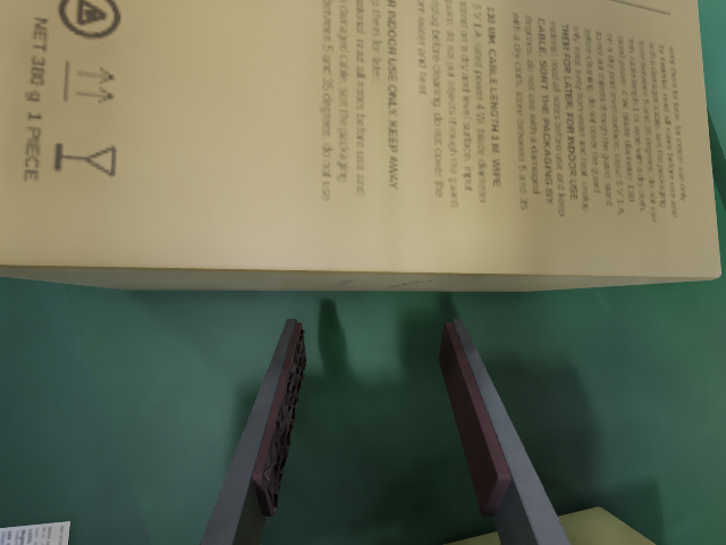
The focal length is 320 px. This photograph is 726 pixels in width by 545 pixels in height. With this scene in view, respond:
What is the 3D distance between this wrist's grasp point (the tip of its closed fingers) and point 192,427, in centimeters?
9.6

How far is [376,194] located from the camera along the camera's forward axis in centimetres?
7.9

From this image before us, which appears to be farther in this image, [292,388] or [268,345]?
[268,345]

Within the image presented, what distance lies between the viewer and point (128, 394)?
140 mm

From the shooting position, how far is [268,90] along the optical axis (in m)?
0.075

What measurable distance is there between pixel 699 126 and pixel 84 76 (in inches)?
6.90

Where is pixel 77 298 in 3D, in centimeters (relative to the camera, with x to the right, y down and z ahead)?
(-12.6, 1.1, 13.9)

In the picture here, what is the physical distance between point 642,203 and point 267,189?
111 millimetres

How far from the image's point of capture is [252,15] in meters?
0.075

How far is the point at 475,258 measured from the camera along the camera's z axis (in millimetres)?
84

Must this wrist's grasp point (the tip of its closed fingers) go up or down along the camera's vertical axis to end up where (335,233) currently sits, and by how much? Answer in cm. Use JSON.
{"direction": "up", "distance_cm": 3.6}

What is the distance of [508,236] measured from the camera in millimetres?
86

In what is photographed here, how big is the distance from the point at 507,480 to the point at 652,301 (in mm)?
211

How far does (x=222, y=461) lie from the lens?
14.6 centimetres

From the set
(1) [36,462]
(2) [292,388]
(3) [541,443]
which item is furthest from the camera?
(3) [541,443]

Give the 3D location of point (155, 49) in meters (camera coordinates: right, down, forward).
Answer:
(-0.046, -0.050, 0.070)

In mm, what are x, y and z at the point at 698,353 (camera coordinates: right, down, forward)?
(225, 54, 212)

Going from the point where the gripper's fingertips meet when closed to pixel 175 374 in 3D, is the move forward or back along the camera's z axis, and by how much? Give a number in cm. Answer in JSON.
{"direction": "forward", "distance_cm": 2.3}

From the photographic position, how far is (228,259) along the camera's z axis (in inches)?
2.78

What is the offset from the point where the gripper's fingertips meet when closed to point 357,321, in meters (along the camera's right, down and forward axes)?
(-0.007, -0.001, 0.043)

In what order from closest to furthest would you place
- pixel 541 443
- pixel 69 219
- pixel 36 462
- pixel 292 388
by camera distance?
pixel 69 219
pixel 292 388
pixel 36 462
pixel 541 443

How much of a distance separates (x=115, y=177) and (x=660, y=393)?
29.6 centimetres

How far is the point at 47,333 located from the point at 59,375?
0.74 inches

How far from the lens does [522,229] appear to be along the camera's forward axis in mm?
87

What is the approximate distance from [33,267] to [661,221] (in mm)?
164

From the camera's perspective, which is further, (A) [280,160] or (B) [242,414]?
(B) [242,414]

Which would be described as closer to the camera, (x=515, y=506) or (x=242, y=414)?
(x=515, y=506)
